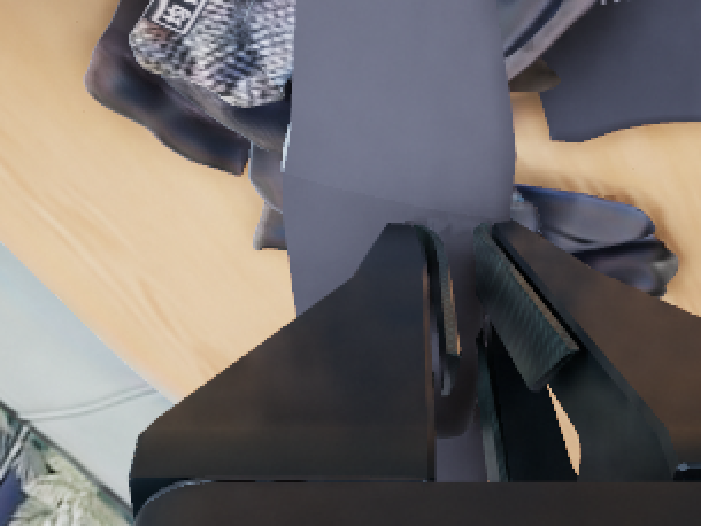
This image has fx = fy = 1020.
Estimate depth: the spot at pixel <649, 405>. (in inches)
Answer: 2.9 in, roughly.
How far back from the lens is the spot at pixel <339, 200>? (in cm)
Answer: It's roughly 14.3 cm from the lens.
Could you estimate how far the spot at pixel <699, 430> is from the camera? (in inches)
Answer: 2.8 in or so.
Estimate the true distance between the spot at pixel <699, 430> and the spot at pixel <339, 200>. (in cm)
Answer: That's roughly 8.0 cm.
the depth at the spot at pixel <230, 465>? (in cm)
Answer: Somewhere near 6.9 cm.
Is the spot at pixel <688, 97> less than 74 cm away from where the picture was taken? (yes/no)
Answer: Yes.
